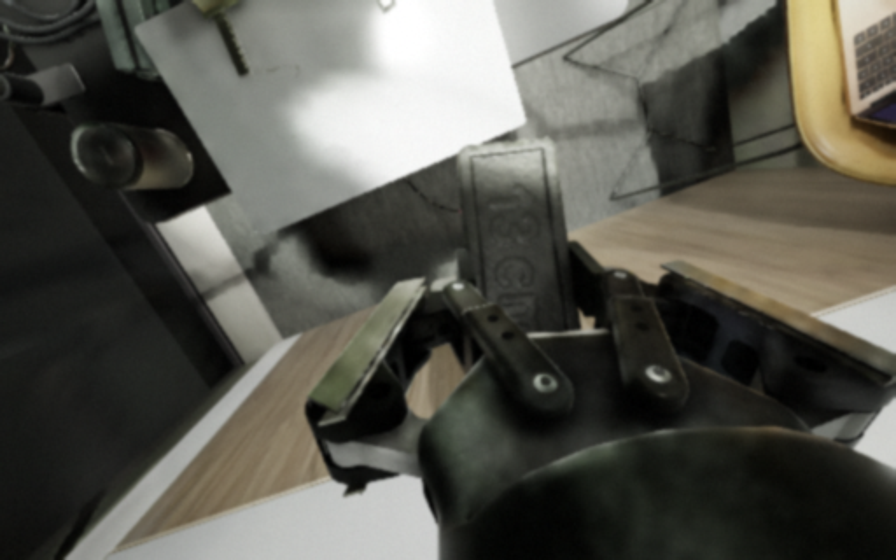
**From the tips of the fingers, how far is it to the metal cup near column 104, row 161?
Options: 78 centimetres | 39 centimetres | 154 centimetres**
39 centimetres

